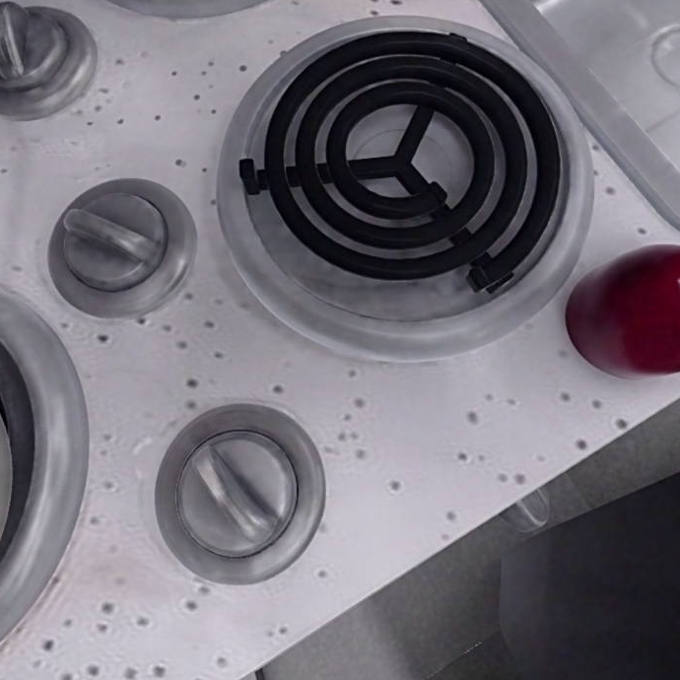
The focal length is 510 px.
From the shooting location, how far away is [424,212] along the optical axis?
163mm

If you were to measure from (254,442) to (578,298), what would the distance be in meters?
0.112

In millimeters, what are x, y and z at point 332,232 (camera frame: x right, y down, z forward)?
(-3, -39, 175)

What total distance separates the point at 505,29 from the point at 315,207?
4.40 inches

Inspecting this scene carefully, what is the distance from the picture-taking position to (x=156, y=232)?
17.0cm

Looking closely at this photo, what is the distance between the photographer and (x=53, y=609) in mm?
161

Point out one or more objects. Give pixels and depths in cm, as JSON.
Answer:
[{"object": "stove knob", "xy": [224, 476], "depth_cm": 14.7}, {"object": "dark red toy food", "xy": [677, 313], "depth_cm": 13.5}]

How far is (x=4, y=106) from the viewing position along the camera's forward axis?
18.7 centimetres

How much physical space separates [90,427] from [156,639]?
6.7 cm

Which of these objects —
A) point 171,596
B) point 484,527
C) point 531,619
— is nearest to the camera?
point 531,619

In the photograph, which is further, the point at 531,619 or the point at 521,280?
the point at 521,280

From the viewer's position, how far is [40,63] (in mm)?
183

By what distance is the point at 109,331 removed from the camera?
17.6 centimetres

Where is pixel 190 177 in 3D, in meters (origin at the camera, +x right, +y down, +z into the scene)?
(-0.056, -0.062, 0.185)

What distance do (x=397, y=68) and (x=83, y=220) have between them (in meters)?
0.119

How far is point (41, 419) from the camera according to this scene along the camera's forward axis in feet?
0.522

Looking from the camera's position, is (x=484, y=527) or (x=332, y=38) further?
(x=484, y=527)

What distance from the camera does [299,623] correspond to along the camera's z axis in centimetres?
15.9
